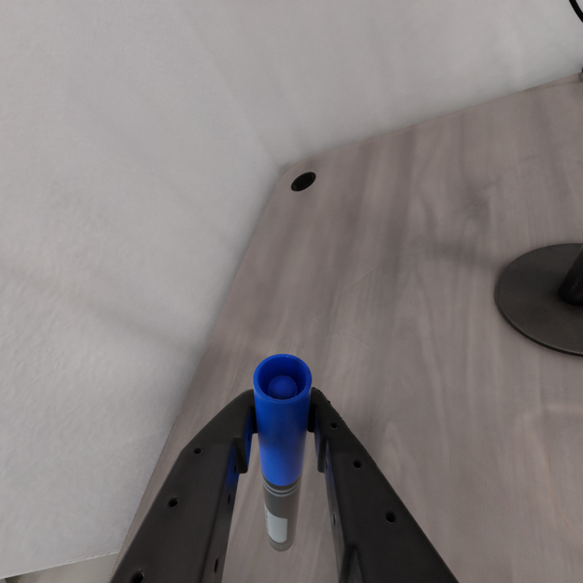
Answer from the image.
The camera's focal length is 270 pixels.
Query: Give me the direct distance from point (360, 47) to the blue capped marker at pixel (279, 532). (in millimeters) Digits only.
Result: 603
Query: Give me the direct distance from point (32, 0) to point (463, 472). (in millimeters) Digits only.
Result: 632
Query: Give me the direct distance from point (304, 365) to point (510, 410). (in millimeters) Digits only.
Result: 269
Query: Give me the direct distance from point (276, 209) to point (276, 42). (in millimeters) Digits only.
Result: 276
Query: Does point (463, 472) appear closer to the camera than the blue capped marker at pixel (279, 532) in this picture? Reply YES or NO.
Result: NO
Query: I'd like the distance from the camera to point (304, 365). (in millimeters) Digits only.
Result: 63
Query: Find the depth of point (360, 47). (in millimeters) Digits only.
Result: 431
